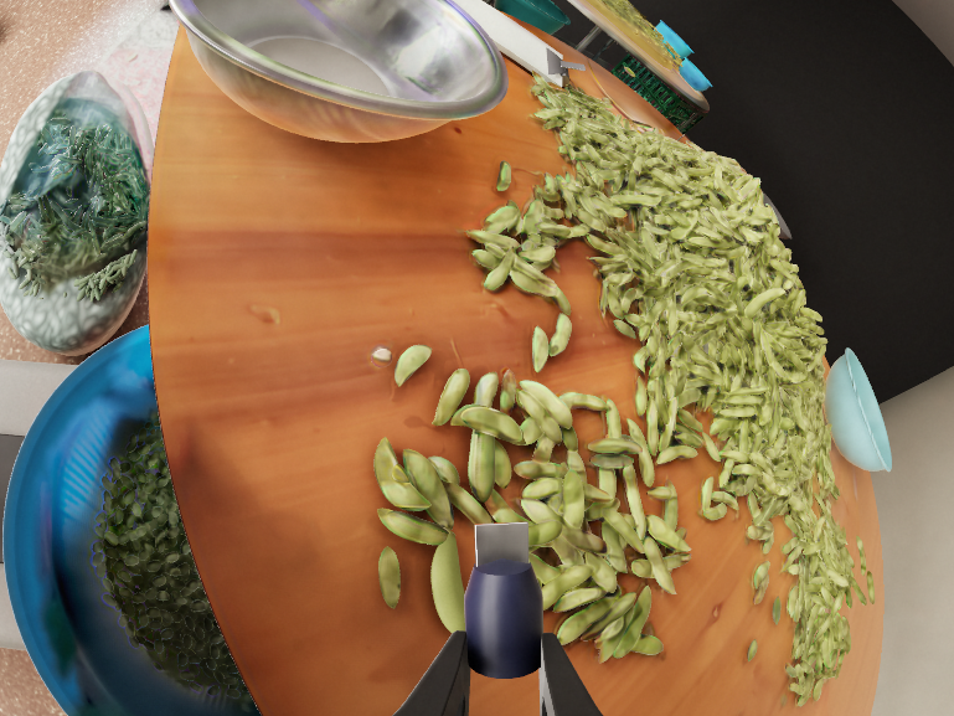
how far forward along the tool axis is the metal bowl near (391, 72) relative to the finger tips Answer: Approximately 28.8 cm
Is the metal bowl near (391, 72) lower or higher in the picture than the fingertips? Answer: Higher
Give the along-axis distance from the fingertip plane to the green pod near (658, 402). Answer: Approximately 22.9 cm
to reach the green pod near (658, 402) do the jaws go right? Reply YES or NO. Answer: YES
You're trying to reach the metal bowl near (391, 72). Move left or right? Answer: Left
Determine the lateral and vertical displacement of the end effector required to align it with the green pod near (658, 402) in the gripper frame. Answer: Right 10.8 cm, down 2.5 cm
